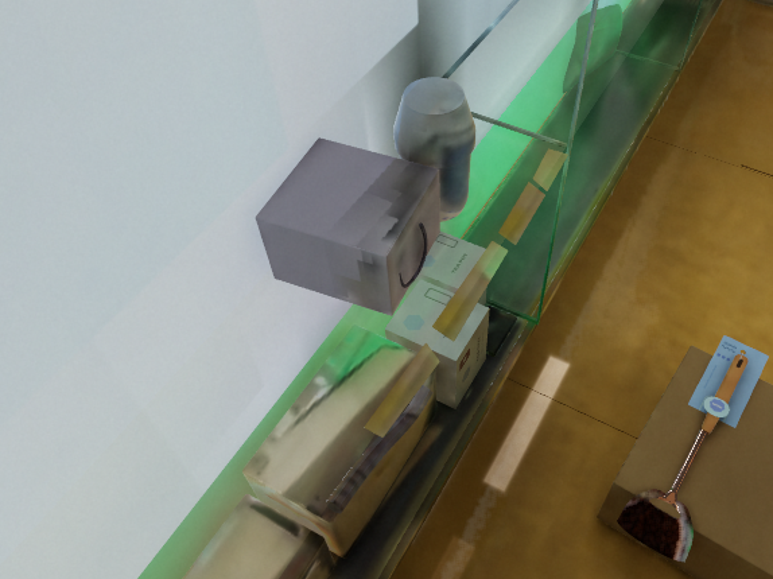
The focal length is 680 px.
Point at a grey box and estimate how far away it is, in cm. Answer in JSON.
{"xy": [309, 239], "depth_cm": 62.7}
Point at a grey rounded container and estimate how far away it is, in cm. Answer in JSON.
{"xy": [423, 123], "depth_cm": 65.0}
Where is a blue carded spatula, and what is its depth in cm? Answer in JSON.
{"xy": [722, 404], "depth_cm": 105.9}
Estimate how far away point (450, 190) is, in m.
0.716
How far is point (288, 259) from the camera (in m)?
0.666
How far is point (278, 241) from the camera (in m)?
0.650
